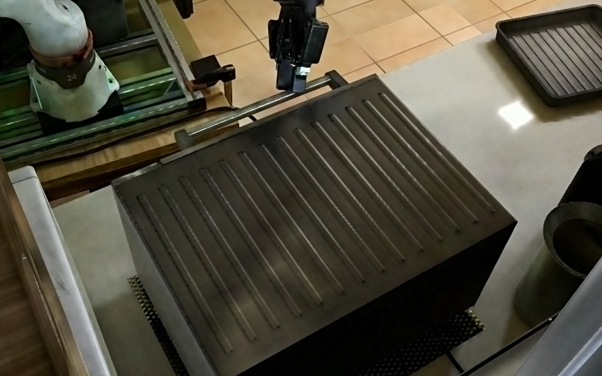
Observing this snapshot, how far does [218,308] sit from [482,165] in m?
0.668

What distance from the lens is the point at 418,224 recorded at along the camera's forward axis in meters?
0.826

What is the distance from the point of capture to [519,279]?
1082 mm

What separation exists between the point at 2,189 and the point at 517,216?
831 millimetres

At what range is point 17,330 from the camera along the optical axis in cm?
65.5

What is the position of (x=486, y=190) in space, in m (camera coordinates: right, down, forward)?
(0.239, 0.003, 0.865)

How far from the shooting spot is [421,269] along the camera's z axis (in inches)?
30.95

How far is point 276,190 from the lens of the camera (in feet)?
2.781

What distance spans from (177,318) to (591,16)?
1197 mm

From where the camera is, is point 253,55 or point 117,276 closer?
point 117,276

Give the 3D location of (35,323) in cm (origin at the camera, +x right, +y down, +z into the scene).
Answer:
(-26.4, 13.4, 66.1)

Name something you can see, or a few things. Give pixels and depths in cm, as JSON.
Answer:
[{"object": "baking tray", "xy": [596, 56], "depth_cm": 142.8}, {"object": "toaster oven", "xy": [405, 238], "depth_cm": 81.2}]

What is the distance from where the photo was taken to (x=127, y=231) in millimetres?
900

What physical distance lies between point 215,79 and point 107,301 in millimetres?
617

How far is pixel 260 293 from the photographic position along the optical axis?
29.78 inches

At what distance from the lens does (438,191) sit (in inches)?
33.86

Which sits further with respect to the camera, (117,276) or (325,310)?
(117,276)

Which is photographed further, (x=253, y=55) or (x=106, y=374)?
(x=253, y=55)
